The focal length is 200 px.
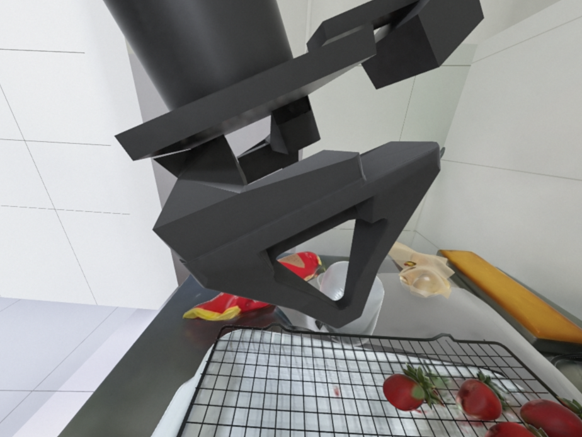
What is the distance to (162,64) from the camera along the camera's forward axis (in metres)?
0.064

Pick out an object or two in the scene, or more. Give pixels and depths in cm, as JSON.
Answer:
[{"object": "yellow loaf cake", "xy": [531, 326], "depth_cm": 34.6}, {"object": "strawberries", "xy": [581, 434], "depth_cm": 16.7}]

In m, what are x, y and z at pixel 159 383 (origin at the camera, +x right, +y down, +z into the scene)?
(-0.187, 0.234, 0.266)

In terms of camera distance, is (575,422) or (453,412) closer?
(575,422)

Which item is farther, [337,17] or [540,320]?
[540,320]

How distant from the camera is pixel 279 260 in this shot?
1.451 feet

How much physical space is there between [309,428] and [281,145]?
0.316 meters

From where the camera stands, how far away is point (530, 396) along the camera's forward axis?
0.218m

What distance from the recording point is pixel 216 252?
41 mm

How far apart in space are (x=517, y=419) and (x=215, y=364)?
0.355 metres

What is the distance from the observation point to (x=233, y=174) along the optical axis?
0.064 m

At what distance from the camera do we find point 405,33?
87 mm

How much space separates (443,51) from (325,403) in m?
0.353

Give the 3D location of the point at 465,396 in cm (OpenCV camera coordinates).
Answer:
(17.9, 18.4, 19.6)

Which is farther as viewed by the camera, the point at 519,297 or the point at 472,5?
the point at 519,297

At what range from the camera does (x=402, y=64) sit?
99mm

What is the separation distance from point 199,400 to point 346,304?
230mm

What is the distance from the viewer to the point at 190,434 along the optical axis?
0.606 feet
